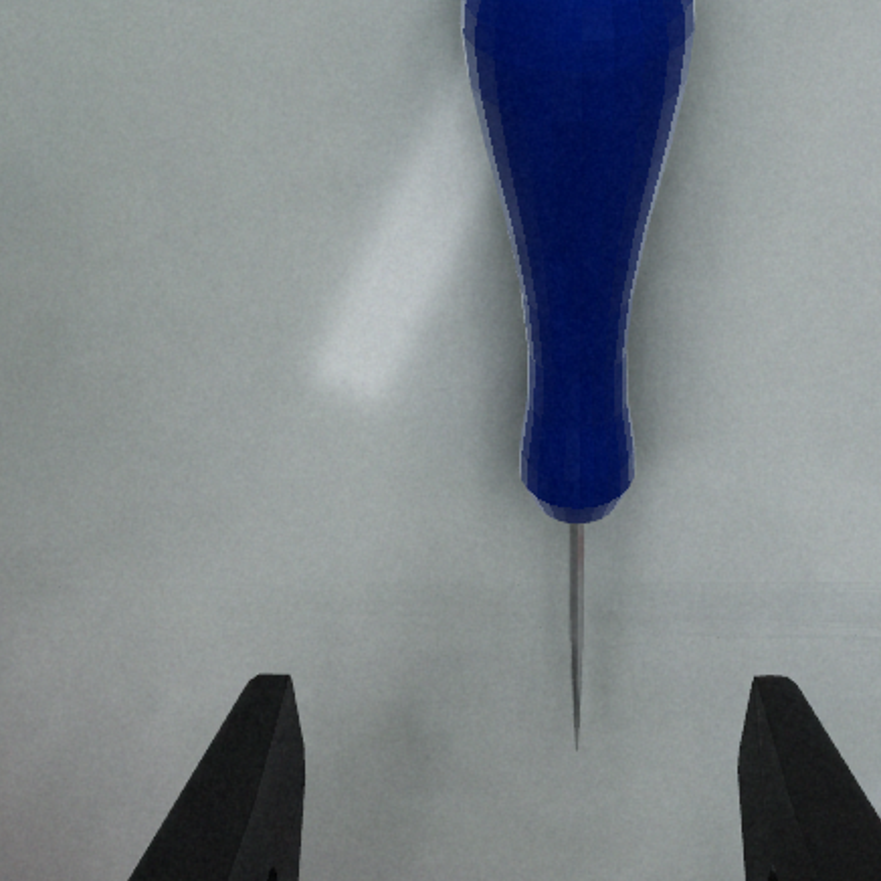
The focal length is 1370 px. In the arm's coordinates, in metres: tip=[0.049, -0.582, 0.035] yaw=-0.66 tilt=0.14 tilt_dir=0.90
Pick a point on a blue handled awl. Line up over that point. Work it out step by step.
Blue handled awl: pixel (556, 91)
Where the gripper would land: (519, 382)
Error right in the picture ≈ 0.003 m
Error up in the picture ≈ 0.045 m
Picture right, in the arm's axes = (cos(yaw), sin(yaw)) = (cos(-0.66), sin(-0.66)) = (0.790, -0.613)
Picture up, in the arm's axes = (-sin(yaw), cos(yaw)) = (0.613, 0.790)
Move = error right · picture right + error up · picture up = 0.003 · (0.790, -0.613) + 0.045 · (0.613, 0.790) = (0.030, 0.034) m
Target = tip + move = (0.049, -0.582) + (0.030, 0.034) = (0.079, -0.548) m
Length of the move = √(0.030² + 0.034²) = 0.045 m
Lined up before moving (within 0.02 m)? 0.045 ≥ 0.02, so no
